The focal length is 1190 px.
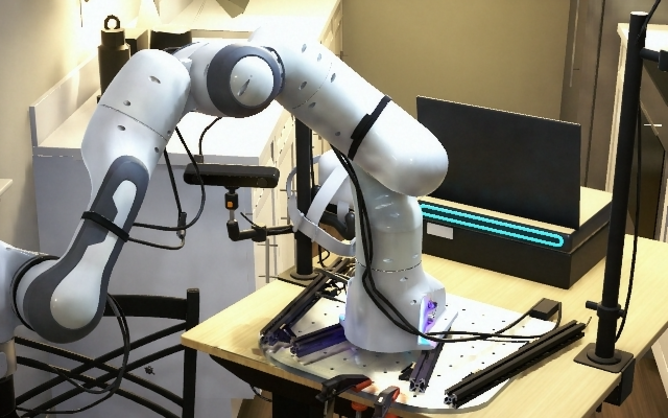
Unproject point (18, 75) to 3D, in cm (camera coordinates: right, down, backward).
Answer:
(-83.9, -35.4, -315.0)

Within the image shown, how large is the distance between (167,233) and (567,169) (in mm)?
1452

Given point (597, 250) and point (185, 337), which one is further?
point (597, 250)

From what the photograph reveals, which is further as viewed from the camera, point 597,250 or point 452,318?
point 597,250

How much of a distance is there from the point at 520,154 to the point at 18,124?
4.936 feet

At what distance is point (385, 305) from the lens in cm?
193.7

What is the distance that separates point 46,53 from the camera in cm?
336.4

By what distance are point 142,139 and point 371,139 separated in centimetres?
36.9

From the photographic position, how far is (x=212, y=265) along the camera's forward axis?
132.99 inches

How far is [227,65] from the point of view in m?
1.616

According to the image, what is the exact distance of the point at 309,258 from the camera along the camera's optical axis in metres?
2.316

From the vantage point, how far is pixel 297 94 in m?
1.748

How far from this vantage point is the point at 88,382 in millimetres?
2511

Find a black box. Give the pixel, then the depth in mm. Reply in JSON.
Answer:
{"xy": [443, 247], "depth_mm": 2421}

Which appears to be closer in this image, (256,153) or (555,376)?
(555,376)

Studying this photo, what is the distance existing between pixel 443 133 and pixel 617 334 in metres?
0.551

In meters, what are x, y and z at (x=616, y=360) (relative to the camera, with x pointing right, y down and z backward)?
(0.480, 0.256, -2.014)

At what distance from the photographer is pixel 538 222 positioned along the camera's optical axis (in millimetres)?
2315
